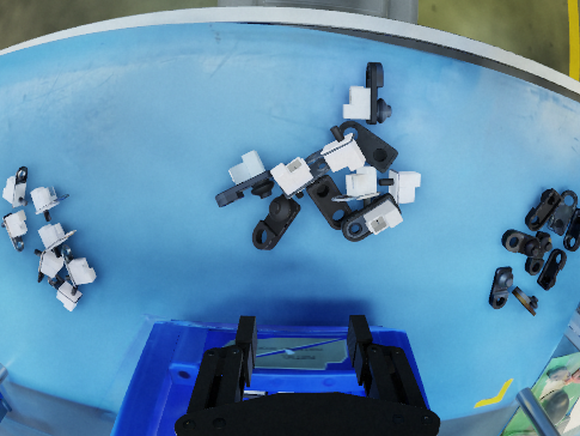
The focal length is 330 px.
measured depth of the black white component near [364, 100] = 214 mm
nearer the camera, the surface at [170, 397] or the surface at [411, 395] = the surface at [411, 395]
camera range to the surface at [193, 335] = 213 mm
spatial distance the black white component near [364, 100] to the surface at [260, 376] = 196 mm
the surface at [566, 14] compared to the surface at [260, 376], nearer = the surface at [260, 376]
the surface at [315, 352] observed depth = 206 mm
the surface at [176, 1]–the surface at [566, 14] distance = 1551 mm
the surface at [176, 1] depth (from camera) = 879 mm
